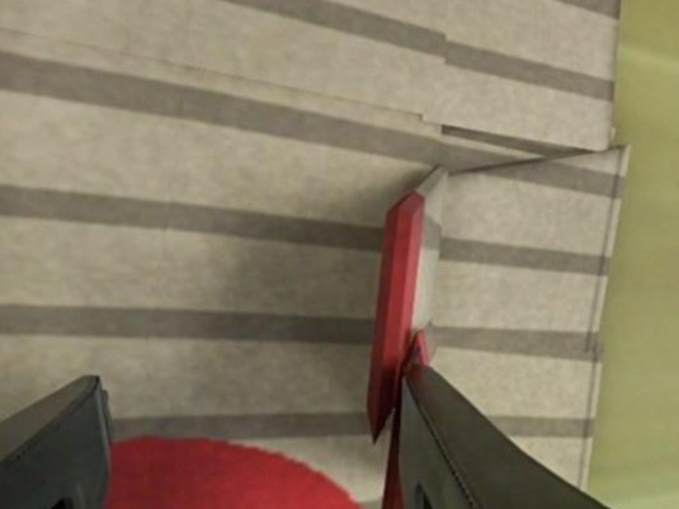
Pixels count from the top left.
Between the point at column 264, row 180 and the point at column 661, row 319, the one lying at greater depth is the point at column 661, row 319.
In this photo, of the point at column 451, row 439 and the point at column 650, row 314, the more distant one is the point at column 650, row 314.
The point at column 650, row 314 and the point at column 571, row 108 are 0.093 meters apart.
The camera depth at the point at column 248, row 392 is 0.177 meters.
Going straight from the point at column 661, row 319 to the point at column 264, row 180 covers 0.173 meters.
The depth gap between the point at column 102, row 208 and the farther point at column 571, row 108 is 0.060 meters.
